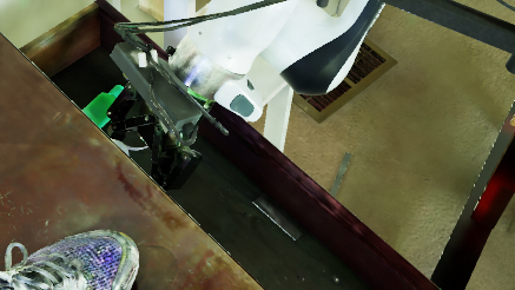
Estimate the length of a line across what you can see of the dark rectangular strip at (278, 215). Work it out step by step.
Physical size ~ 7.6 cm
Edge pixels: (258, 197), (300, 235)
Size in the image = sqrt((300 - 258)**2 + (235 - 197)**2) = 57 px
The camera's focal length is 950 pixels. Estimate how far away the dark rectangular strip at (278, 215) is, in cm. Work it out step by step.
Depth = focal length * physical size / size in the image = 950 * 7.6 / 57 = 126.7 cm
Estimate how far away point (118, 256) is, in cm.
99.6
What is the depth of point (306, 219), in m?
1.221
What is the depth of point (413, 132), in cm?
216.9
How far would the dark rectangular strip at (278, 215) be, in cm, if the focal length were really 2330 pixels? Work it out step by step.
Depth = focal length * physical size / size in the image = 2330 * 7.6 / 57 = 310.7 cm
